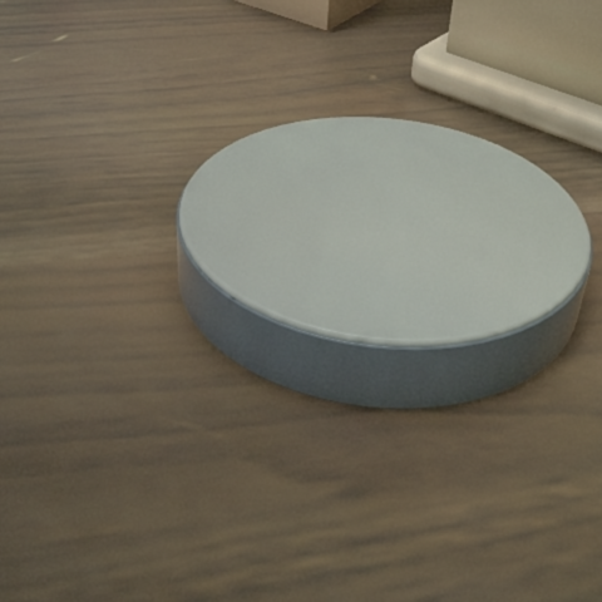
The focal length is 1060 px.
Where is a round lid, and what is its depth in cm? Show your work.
Position in the image: (492, 286)
Edges: (177, 237), (585, 288)
Apparent size = √((585 - 177)² + (288 - 237)²) = 411 px
Real size ≈ 8.0 cm
Distance = focal length × real size / apparent size = 1060 × 8.0 / 411 = 20.6 cm
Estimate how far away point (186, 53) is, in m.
0.316
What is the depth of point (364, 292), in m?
0.199
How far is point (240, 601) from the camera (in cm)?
16.2
